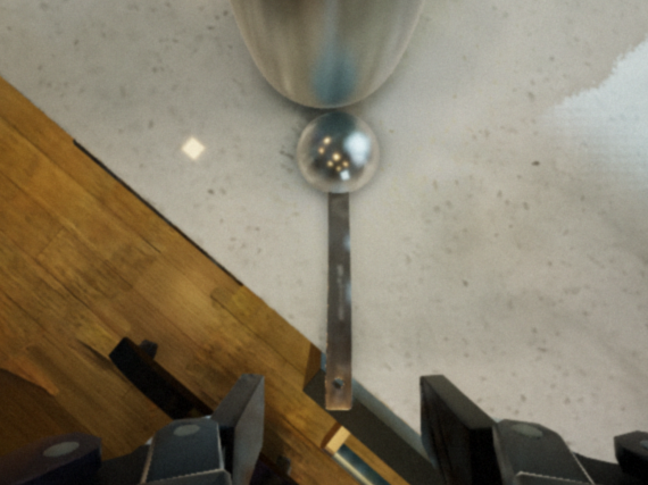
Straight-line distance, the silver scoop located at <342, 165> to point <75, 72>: 15.8 centimetres.
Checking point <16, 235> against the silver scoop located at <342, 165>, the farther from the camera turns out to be point <16, 235>.
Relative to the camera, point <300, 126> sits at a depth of 18.5 centimetres.
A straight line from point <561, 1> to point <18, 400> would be 151.8 centimetres long.
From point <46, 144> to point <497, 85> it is 139.8 centimetres.
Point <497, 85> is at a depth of 18.6 centimetres.
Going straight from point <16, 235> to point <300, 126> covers 134.0 centimetres.
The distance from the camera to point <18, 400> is 106.4 centimetres.
